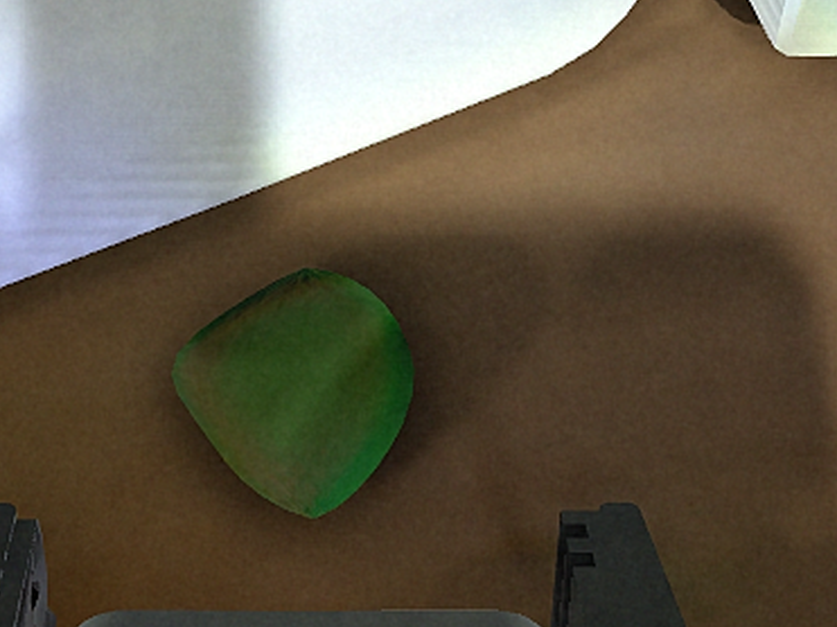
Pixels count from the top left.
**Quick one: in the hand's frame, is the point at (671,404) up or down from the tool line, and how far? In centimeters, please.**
down 1.4 cm

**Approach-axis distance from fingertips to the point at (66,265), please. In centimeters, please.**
6.3 cm

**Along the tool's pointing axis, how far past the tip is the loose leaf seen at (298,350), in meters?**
0.047 m

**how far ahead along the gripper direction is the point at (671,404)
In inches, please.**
1.9 in

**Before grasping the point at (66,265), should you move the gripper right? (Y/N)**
N

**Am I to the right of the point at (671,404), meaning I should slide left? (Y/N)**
N

